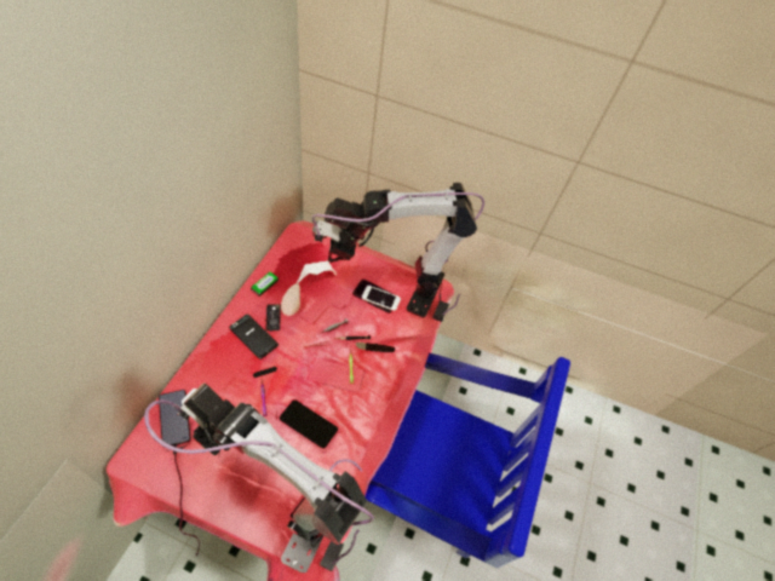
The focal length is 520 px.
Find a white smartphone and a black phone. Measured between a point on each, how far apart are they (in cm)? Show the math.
White smartphone: at (382, 298), depth: about 174.2 cm
Black phone: at (306, 423), depth: about 147.8 cm
Gap across the image: about 40.7 cm
Depth gap = 174.2 - 147.8 = 26.4 cm
Straight-line distance = sqrt(gap across the image^2 + depth gap^2) = sqrt(40.7^2 + 26.4^2) = 48.5 cm
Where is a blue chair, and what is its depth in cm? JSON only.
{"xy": [442, 465], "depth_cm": 171.4}
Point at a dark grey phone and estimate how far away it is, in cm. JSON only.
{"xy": [251, 326], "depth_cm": 163.7}
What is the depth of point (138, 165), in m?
1.054
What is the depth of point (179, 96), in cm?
108.9
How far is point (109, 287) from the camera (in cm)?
112.0
